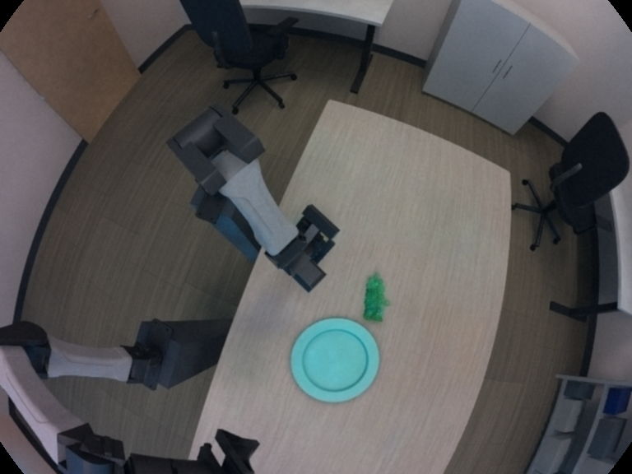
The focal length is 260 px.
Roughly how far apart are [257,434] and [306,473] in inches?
8.11

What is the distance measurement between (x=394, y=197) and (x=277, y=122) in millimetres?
1332

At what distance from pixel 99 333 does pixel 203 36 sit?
7.063 feet

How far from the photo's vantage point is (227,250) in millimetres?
1511

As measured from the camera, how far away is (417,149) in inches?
34.41

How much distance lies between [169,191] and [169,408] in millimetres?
1473

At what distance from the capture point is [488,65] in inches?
53.63

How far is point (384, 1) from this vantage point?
1310 mm

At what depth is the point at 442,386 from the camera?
0.645 m

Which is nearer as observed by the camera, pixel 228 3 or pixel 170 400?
pixel 228 3

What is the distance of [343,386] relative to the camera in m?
0.643

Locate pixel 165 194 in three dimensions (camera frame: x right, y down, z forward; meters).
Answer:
(-1.063, -0.300, 1.609)

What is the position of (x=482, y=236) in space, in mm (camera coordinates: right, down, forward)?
(587, -1, 785)

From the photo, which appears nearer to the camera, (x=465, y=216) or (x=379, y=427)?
(x=379, y=427)

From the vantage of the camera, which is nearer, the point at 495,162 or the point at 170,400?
the point at 170,400

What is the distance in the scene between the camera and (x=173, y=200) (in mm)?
1598

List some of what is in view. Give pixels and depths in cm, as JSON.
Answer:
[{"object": "turquoise plate", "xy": [350, 360], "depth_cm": 66.4}]

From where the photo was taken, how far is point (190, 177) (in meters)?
1.649
